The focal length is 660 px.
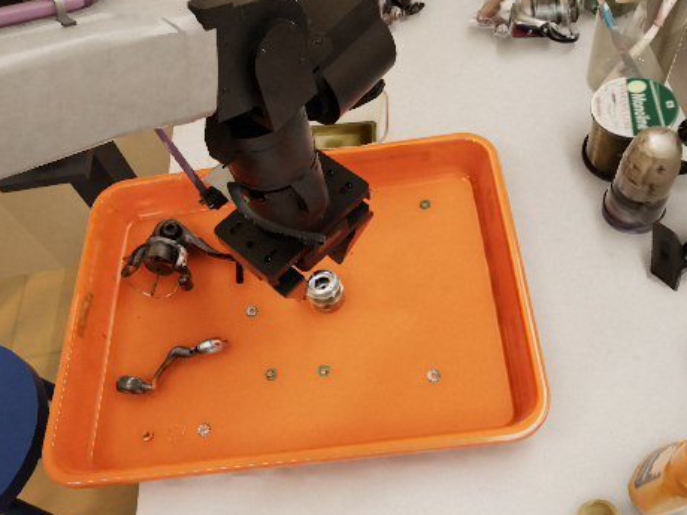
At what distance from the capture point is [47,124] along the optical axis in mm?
261

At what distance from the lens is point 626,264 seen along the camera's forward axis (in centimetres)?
58.6

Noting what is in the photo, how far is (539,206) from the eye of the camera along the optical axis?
633mm

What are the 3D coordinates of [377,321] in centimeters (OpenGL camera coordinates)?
(3.0, -5.8, -59.1)

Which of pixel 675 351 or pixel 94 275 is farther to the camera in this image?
pixel 94 275

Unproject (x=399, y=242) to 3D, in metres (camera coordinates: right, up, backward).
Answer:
(0.054, 0.014, -0.633)

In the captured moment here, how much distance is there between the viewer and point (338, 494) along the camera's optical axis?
1.701 ft

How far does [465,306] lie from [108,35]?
0.402m

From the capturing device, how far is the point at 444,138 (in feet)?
2.092

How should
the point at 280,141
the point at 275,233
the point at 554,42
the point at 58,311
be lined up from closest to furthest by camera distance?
1. the point at 280,141
2. the point at 275,233
3. the point at 554,42
4. the point at 58,311

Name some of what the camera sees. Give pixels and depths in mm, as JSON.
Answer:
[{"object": "fishing reel", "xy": [511, 17], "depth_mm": 719}, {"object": "orange bottle", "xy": [665, 475], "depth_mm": 428}]

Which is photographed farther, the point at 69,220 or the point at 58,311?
the point at 58,311

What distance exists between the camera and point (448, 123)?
0.708 metres

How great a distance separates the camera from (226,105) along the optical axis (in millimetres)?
322

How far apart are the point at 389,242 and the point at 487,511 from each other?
10.17 inches

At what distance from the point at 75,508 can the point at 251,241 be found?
43.15 inches

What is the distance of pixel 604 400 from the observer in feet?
1.724

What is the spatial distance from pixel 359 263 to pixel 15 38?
41.3cm
